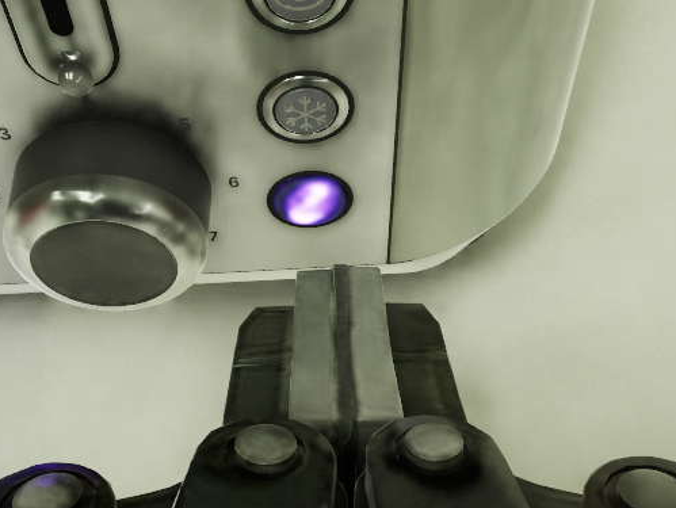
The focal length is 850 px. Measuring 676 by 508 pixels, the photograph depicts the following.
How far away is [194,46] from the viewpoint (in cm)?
10.1

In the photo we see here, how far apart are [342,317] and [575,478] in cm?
6.9

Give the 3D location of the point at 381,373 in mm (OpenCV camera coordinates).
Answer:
(4, 12, 88)

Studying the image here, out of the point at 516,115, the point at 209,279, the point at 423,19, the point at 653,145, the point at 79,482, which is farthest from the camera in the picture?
the point at 653,145

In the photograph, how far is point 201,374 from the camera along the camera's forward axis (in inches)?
6.15

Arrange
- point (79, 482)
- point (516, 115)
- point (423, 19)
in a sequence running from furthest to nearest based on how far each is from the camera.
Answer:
point (516, 115) > point (423, 19) > point (79, 482)

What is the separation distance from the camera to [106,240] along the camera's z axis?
109 millimetres

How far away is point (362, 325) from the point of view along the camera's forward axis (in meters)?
0.097

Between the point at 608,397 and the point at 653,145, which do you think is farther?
the point at 653,145

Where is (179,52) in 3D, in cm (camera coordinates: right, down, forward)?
(-1.9, -2.4, 10.2)

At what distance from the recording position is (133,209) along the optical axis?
10.5cm

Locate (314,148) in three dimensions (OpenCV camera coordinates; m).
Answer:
(-0.003, -0.014, 0.116)

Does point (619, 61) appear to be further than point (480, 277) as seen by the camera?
Yes

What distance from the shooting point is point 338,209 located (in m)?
0.126

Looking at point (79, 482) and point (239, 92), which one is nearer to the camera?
point (79, 482)

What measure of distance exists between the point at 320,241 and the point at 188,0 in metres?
0.047

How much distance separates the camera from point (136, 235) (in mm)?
108

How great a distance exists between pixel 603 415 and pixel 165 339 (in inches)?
3.17

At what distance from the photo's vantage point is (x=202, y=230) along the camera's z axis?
11.3 cm

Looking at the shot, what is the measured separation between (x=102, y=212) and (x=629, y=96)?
0.131 meters

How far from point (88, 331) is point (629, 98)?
4.94 inches

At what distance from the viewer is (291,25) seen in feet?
0.325

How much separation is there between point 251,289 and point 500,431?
2.11 inches
